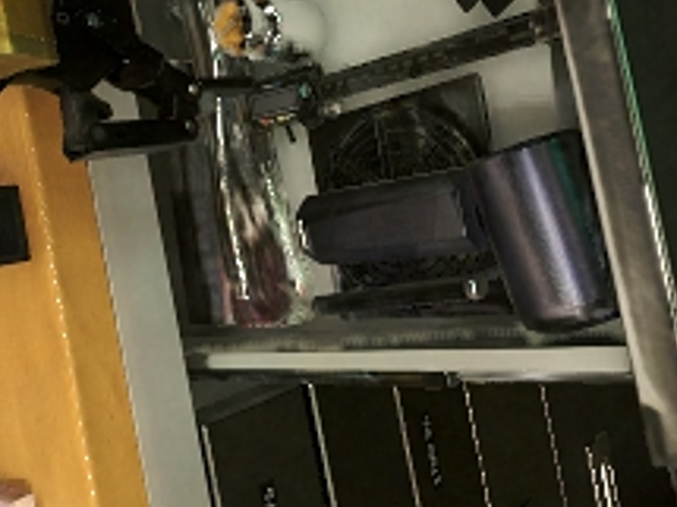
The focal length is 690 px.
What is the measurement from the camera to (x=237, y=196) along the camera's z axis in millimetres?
458

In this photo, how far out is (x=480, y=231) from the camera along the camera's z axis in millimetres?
313

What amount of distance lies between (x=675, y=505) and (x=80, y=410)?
0.848 meters

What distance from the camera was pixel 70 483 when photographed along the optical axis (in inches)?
15.89

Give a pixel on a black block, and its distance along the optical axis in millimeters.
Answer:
(1, 206), 404 millimeters

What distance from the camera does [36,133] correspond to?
0.382 m

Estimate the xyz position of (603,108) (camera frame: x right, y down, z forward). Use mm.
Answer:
(93, -53, 238)

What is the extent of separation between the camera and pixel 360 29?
1.303 feet

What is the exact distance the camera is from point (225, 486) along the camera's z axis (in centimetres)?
44.8

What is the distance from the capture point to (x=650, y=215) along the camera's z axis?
23.4cm

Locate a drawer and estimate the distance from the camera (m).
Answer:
(458, 502), 0.602 m

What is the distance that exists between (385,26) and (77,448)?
29.2 cm

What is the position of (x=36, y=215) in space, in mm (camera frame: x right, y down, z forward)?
(-168, -24, 384)

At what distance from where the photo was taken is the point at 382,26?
1.267 ft
